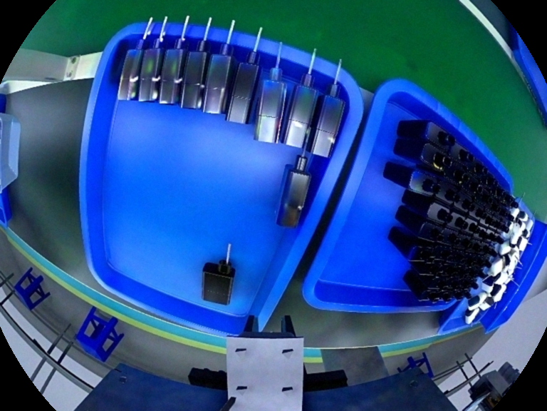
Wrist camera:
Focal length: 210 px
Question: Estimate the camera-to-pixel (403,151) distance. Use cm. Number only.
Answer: 20.1

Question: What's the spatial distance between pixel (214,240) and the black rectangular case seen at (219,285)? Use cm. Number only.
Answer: 6.0

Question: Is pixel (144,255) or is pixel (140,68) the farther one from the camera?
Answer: pixel (144,255)

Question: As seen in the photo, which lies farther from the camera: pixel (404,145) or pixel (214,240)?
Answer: pixel (214,240)

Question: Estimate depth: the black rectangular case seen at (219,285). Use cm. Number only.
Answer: 25.4

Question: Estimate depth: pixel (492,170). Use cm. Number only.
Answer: 20.7

